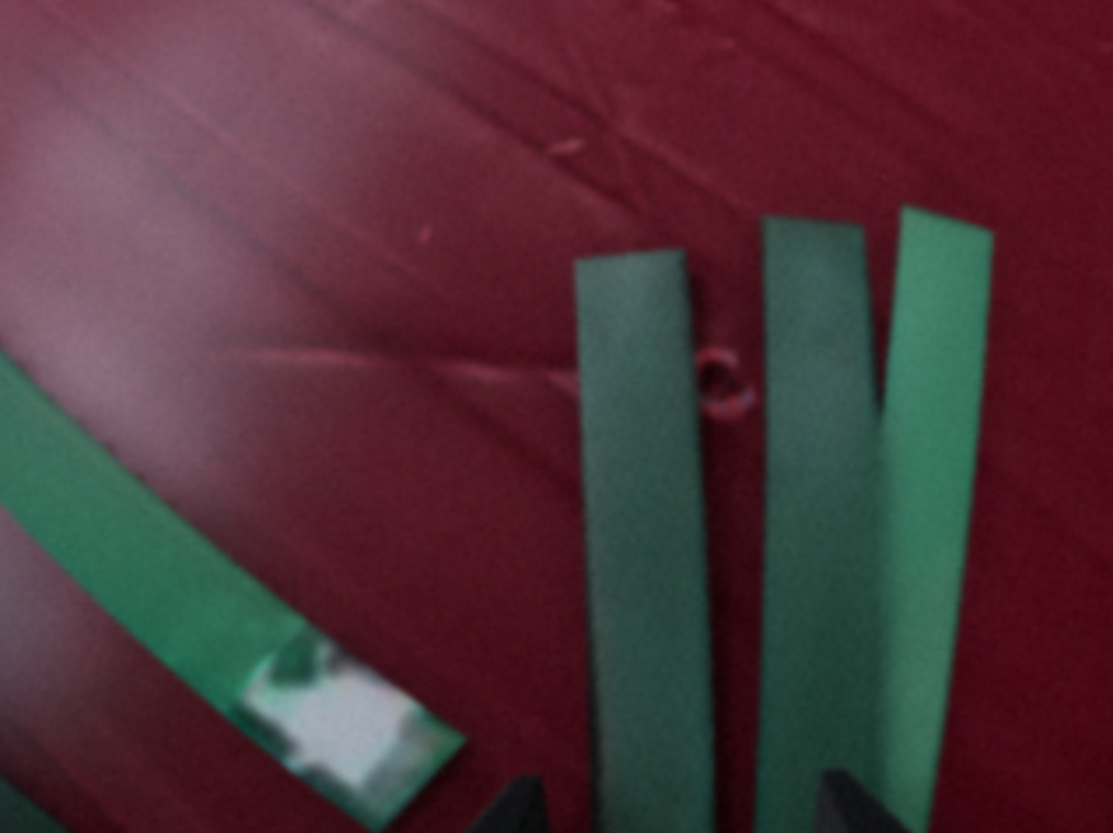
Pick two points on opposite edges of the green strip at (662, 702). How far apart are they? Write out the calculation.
Real size ≈ 1.6 cm
Endpoints: (588, 704), (709, 701)
Size in pixels = √((709 - 588)² + (704 - 701)²) = 121 px
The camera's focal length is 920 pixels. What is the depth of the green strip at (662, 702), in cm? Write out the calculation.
Depth = focal length × real size / size in pixels = 920 × 1.6 / 121 = 12.2 cm
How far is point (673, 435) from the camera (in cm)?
12.3
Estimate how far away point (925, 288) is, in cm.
13.6
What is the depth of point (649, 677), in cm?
11.7
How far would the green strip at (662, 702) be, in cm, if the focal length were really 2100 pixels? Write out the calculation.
Depth = focal length × real size / size in pixels = 2100 × 1.6 / 121 = 27.8 cm
